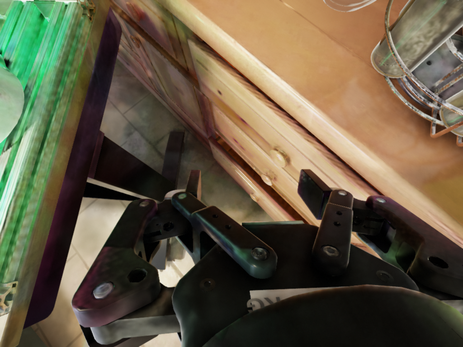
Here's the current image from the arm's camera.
The forward distance from the fingertips along the gripper's axis to the surface at [429, 83] is 6.1 cm.
In the gripper's forward direction, the gap from the tips to the surface at [62, 262] measures 13.4 cm.
Compared with the fingertips, the surface at [62, 262] sits off to the side by 29.4 cm to the left.
With the gripper as reference, the surface at [70, 135] sits to the left.
To line the gripper up with the surface at [429, 83] in its own frame, it must move 7.0 cm up.
From the hand's current position, the surface at [429, 83] is to the right.
The distance from the camera to the surface at [70, 135] is 35.2 cm.
